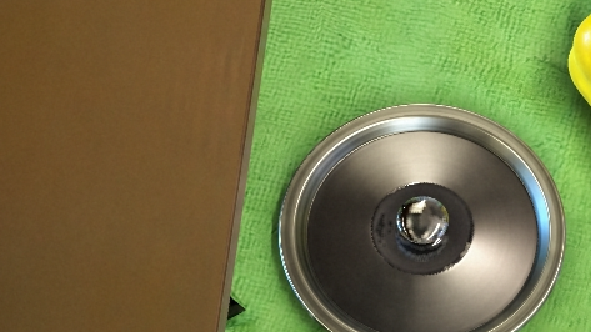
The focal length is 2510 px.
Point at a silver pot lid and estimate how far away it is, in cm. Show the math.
Pixel: (415, 245)
Opposite edges: (278, 234), (566, 234)
Size in pixels = 566 − 278 = 288 px
Actual size ≈ 9.8 cm
Depth = focal length × actual size ÷ size in pixels = 2510 × 9.8 ÷ 288 = 85.4 cm
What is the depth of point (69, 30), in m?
0.758
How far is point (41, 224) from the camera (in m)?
0.729
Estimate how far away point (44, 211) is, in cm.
73.1
